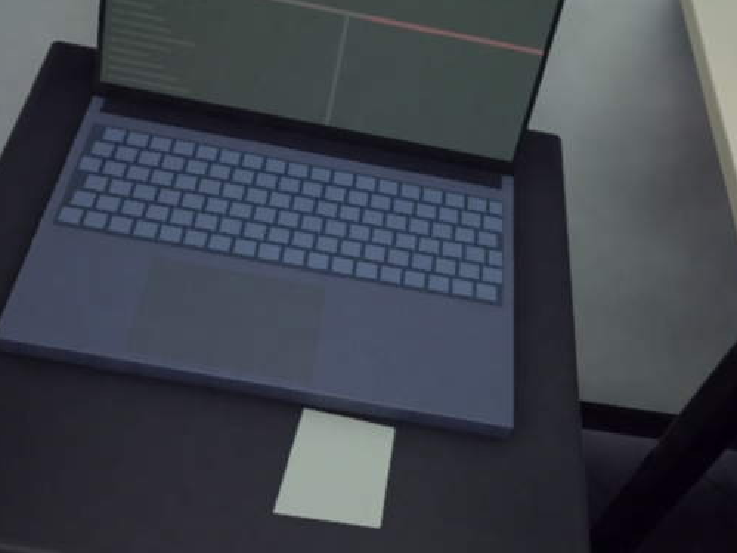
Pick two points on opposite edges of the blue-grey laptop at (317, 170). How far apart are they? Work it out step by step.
Actual size: about 38.1 cm
Endpoints: (75, 138), (513, 196)
Size in pixels = sqrt((513 - 75)^2 + (196 - 138)^2) = 442 px
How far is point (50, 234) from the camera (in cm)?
78.2
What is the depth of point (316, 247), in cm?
81.9
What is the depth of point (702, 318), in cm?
131.2
